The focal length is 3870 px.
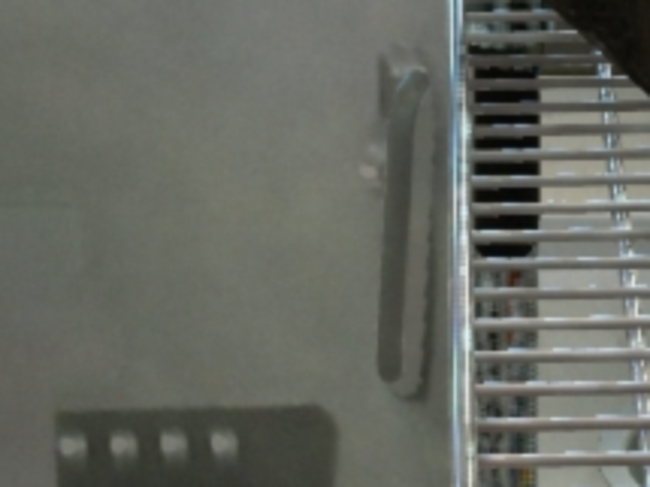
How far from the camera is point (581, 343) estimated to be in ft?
5.440

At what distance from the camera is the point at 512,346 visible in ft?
4.415

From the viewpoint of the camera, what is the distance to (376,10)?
1.359 meters

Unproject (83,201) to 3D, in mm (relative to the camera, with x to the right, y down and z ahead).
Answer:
(-87, -15, 1393)

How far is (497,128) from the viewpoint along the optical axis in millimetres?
1142

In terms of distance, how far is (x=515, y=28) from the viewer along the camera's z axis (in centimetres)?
129.5

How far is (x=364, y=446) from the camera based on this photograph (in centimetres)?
142.6

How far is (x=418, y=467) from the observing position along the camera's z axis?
142.8 centimetres

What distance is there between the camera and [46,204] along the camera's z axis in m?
1.394

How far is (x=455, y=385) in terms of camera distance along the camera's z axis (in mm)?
968
